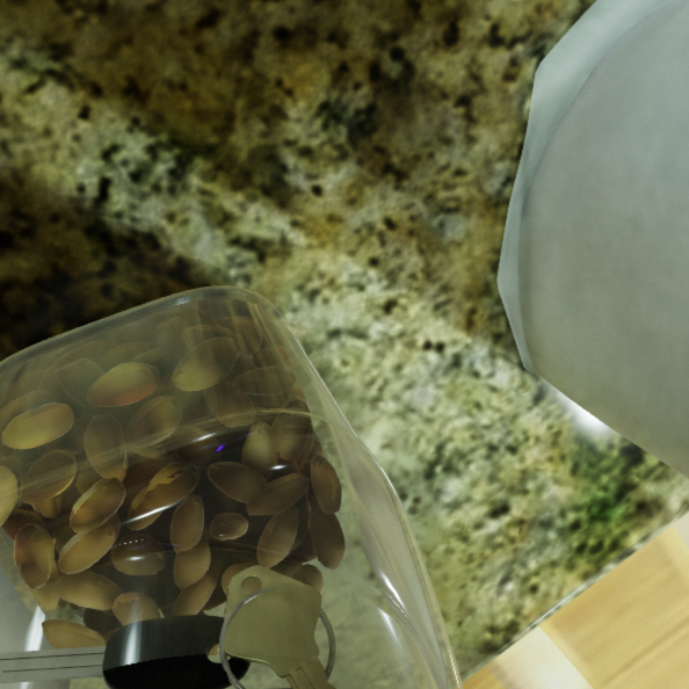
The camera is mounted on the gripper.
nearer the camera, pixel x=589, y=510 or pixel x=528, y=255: Pixel x=528, y=255.
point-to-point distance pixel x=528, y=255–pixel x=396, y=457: 94 mm.
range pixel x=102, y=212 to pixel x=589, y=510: 240 mm.
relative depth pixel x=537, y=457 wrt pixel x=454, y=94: 55 mm.
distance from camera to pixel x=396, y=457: 293 mm.
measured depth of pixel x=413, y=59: 249 mm.
